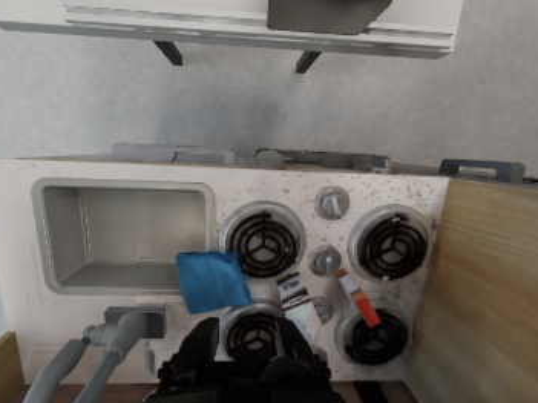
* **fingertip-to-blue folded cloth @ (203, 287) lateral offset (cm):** left 7.3
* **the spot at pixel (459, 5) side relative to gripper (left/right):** right
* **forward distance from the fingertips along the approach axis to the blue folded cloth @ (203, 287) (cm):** 18.0
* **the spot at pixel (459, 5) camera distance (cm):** 26.6
